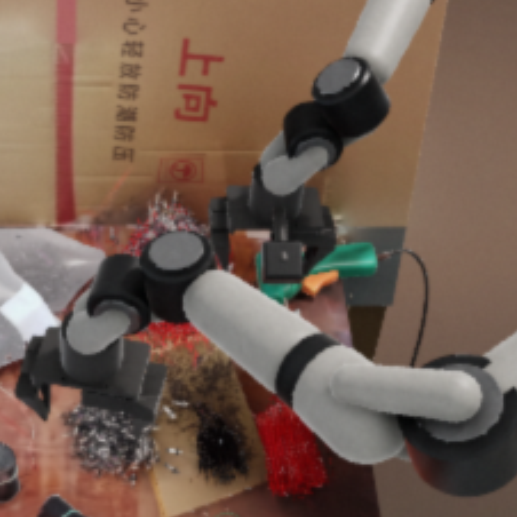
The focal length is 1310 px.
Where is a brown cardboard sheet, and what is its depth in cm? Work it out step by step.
Location: (175, 499)
Edge pixels: (160, 425), (246, 403)
Size in the image = √((246 - 160)² + (425 - 403)²) = 89 px
Actual size ≈ 10.9 cm
Depth = focal length × actual size / size in the image = 1310 × 10.9 / 89 = 160.4 cm
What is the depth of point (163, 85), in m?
1.616
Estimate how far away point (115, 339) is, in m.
1.181
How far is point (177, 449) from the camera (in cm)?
151.3
